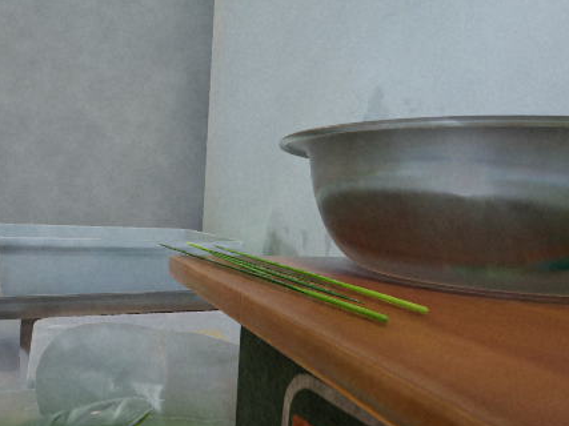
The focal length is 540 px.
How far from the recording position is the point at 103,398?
0.520 meters

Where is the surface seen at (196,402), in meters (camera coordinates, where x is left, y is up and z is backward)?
(0.088, -0.190, -0.537)

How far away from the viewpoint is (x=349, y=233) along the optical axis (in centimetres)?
36.8

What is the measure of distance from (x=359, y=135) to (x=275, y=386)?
0.223m

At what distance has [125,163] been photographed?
181.3 centimetres

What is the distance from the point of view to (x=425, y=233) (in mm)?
316

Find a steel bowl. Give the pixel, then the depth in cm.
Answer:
(372, 196), 33.3 cm

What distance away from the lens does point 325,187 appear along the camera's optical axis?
1.242ft

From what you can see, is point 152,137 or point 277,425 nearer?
point 277,425

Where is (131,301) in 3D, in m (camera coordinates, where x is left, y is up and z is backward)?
(0.294, -0.170, -1.033)

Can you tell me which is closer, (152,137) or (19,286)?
(19,286)

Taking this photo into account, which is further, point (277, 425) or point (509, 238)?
point (277, 425)

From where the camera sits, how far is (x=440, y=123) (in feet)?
0.899

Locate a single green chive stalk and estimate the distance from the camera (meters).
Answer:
(320, 296), 0.261 meters

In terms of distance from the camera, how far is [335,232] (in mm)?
391

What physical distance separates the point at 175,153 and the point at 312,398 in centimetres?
158.4

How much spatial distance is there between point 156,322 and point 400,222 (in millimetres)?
635

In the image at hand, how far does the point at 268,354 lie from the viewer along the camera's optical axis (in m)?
0.449

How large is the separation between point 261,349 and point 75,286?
2.256ft
